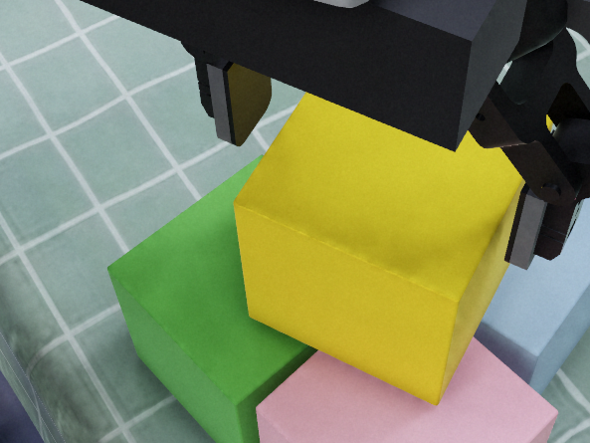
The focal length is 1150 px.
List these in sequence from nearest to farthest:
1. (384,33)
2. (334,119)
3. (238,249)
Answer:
1. (384,33)
2. (334,119)
3. (238,249)

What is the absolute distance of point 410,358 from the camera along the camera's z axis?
0.35 metres

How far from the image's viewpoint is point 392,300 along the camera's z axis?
32.5 centimetres

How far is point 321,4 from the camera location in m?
0.16

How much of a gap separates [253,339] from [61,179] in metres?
0.16

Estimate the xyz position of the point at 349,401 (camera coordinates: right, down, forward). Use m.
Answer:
(0.018, 0.058, 0.368)

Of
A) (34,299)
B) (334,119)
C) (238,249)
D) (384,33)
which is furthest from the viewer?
(34,299)

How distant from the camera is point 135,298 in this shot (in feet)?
1.28

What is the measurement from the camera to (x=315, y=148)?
337 millimetres

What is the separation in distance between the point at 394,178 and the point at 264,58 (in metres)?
0.15

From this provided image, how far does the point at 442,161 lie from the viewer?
0.33 m

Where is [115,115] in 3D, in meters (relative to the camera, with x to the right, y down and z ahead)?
(-0.081, -0.048, 0.521)

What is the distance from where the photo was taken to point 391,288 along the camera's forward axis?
32.0 cm

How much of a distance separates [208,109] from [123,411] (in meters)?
0.15

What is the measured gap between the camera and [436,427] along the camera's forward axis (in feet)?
1.19

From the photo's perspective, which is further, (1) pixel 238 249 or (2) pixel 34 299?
(2) pixel 34 299

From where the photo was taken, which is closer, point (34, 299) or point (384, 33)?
point (384, 33)

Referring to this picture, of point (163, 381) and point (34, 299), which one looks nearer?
point (163, 381)

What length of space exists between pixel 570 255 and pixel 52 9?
29.1 centimetres

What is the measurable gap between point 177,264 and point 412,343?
0.10m

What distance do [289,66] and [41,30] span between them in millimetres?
398

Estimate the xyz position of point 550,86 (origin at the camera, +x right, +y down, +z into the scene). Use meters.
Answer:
(0.060, -0.032, 0.272)

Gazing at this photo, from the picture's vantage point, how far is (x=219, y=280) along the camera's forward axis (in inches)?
15.51
